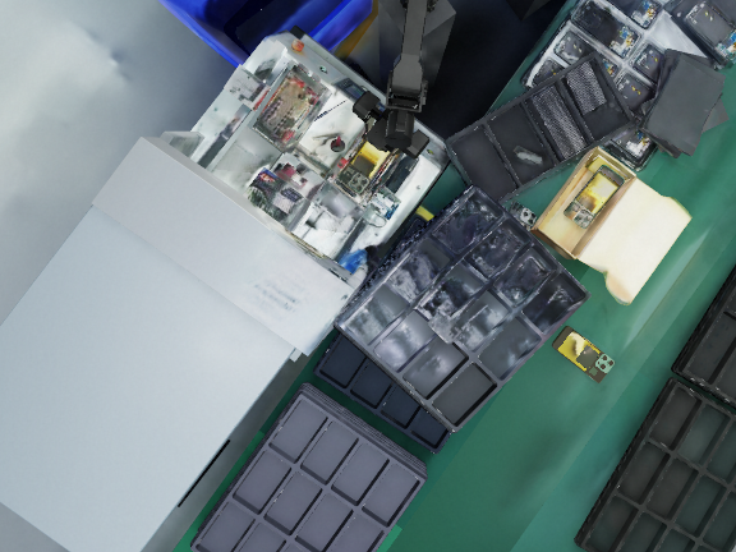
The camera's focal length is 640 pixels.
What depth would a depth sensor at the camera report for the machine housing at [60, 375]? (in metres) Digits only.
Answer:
1.46
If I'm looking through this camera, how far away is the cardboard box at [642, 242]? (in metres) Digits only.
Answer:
1.51
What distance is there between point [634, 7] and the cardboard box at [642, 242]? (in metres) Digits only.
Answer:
0.59
